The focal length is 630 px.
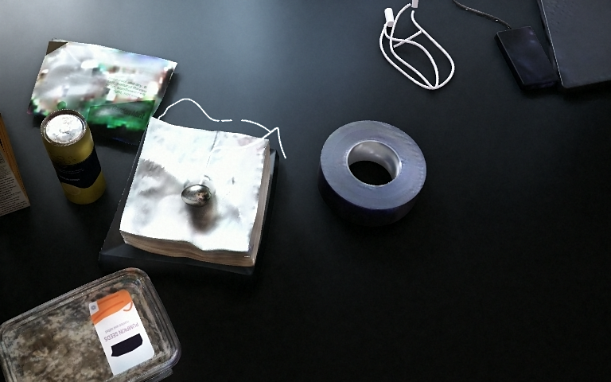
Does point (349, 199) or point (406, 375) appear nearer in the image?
point (406, 375)

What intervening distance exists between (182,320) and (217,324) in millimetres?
45

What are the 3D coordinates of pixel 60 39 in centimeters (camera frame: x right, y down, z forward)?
(-39.6, -24.5, 101.6)

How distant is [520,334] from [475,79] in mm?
448

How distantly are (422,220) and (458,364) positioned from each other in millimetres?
210

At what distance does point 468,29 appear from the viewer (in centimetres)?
113.7

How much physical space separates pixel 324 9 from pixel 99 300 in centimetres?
66.1

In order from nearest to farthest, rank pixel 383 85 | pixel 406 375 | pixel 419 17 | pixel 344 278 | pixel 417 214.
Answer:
pixel 406 375
pixel 344 278
pixel 417 214
pixel 383 85
pixel 419 17

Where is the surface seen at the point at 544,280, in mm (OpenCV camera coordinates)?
(335, 125, 883)

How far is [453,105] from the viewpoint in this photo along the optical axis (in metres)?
1.04

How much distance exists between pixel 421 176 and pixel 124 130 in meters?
0.44

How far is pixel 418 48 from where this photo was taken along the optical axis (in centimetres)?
109.9

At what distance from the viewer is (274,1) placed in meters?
1.13

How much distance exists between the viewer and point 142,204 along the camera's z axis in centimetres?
79.6

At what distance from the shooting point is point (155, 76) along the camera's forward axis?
3.239 ft

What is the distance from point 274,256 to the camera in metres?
0.86

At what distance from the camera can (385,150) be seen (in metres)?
0.93

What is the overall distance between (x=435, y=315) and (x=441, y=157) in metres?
0.26

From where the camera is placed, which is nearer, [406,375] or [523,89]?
[406,375]

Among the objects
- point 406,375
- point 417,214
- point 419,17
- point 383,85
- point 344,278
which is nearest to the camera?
point 406,375

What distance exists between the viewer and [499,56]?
110.8 centimetres

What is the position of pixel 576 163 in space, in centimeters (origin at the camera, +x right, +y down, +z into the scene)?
(42.9, -4.3, 99.8)

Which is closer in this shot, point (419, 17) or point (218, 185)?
point (218, 185)
